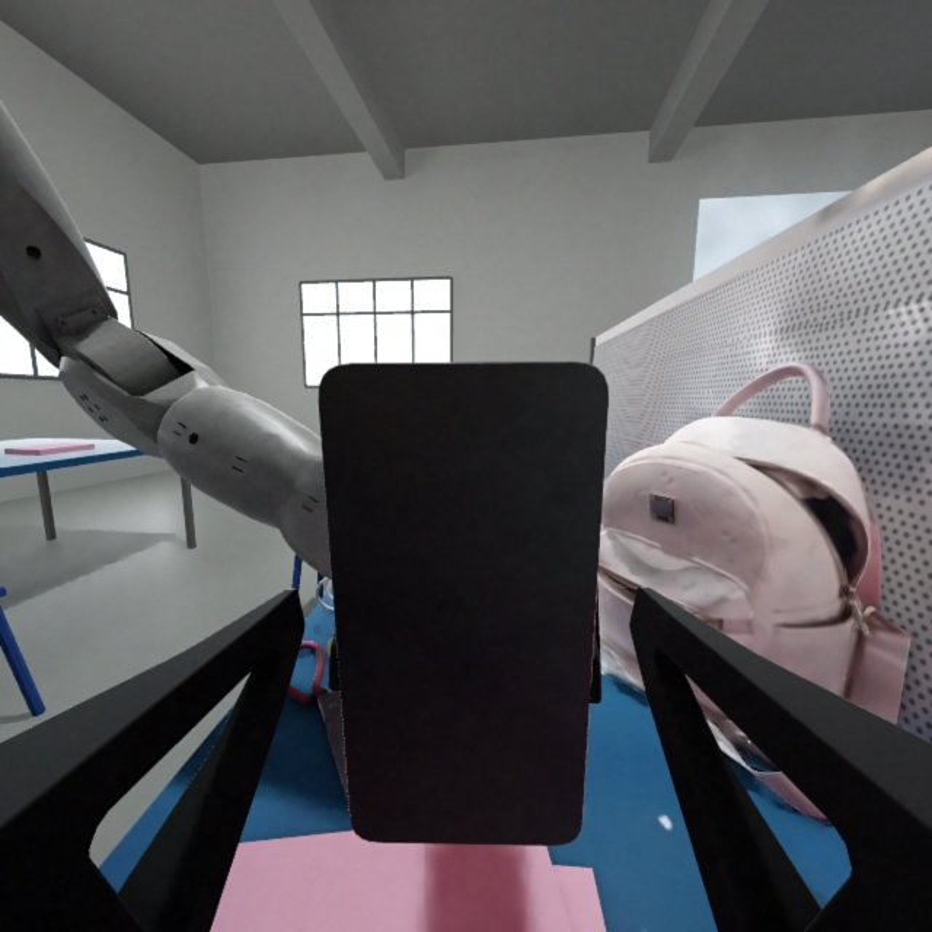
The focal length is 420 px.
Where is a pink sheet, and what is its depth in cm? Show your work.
Location: (583, 896)
Endpoints: (563, 901), (598, 894)
Span in pixels = √((598 − 563)² + (901 − 894)²) = 36 px
True span ≈ 2.1 cm
Depth = focal length × true span / span in pixels = 420 × 2.1 / 36 = 24.5 cm
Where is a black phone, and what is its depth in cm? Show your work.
Location: (434, 755)
Endpoints: (333, 603), (595, 603)
Span in pixels = 595 − 333 = 262 px
True span ≈ 7.8 cm
Depth = focal length × true span / span in pixels = 420 × 7.8 / 262 = 12.5 cm
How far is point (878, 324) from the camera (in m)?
0.431
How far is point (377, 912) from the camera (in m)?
0.231
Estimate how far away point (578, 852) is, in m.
0.269
